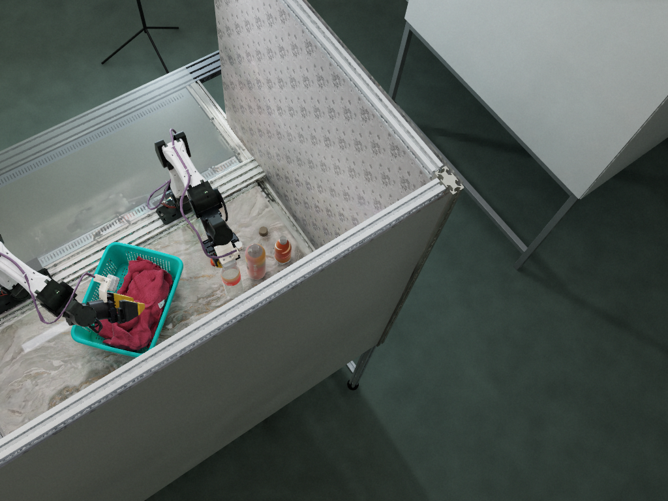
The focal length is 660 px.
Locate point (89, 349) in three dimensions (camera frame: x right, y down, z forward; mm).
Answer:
(-790, 321, 2129)

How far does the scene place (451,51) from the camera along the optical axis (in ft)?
8.97

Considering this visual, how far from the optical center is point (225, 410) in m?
1.68

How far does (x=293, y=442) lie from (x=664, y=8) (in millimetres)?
2094

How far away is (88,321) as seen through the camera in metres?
1.78

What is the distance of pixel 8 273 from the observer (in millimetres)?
1776

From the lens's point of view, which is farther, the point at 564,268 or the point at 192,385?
the point at 564,268

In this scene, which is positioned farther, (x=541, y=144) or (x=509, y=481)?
(x=509, y=481)

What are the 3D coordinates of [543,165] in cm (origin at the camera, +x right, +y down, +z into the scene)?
(84.1, -34.3, 265.4)

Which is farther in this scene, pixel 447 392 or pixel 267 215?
pixel 447 392

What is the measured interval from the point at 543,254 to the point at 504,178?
0.46m

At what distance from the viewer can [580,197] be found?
2603 millimetres

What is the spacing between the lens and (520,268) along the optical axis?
325.1 cm

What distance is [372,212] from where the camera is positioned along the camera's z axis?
5.876 feet

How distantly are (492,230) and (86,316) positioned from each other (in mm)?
2155

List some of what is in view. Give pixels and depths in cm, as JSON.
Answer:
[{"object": "dark red garment", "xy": [161, 285], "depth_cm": 216.1}, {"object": "drink bottle", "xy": [252, 254], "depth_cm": 211.7}, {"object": "orange-brown bottle", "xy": [283, 252], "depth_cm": 221.3}, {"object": "black tripod stand", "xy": [141, 14], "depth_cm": 326.4}]

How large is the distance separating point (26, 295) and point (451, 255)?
192.8cm

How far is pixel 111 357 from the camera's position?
2124mm
